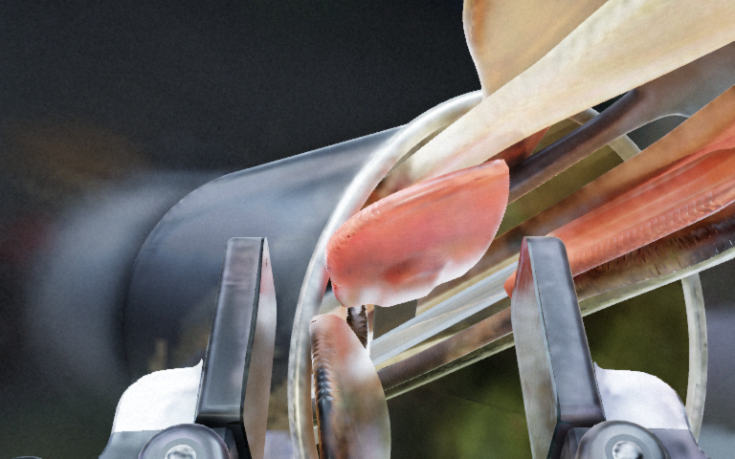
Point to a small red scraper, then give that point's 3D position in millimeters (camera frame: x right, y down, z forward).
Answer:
(397, 258), at (6, 6, 154)

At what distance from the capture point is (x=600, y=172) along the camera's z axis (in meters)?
0.24

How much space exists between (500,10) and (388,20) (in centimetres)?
23.6

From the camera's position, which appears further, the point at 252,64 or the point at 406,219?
the point at 252,64

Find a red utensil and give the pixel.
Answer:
[668,213]

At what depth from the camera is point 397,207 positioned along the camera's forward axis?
135 millimetres

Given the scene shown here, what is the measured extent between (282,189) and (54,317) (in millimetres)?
122

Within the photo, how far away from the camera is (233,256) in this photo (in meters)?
0.13

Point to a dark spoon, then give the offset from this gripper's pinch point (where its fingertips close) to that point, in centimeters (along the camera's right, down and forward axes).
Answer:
(364, 426), offset (-0.6, 2.7, -0.8)

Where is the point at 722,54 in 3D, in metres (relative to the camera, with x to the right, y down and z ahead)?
(0.081, -0.040, 0.182)

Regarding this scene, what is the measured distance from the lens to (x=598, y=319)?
0.28 meters

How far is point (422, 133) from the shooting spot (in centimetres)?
18.8

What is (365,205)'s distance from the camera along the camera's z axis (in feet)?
0.67

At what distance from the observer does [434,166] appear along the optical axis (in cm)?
18.3

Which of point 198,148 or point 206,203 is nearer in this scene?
point 206,203

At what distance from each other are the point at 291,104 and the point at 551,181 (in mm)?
134

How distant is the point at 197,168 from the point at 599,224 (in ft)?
0.63

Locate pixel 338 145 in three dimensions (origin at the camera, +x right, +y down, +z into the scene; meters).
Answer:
(-0.009, -0.025, 0.240)

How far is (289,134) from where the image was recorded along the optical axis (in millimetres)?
348

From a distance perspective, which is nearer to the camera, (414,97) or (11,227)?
(11,227)
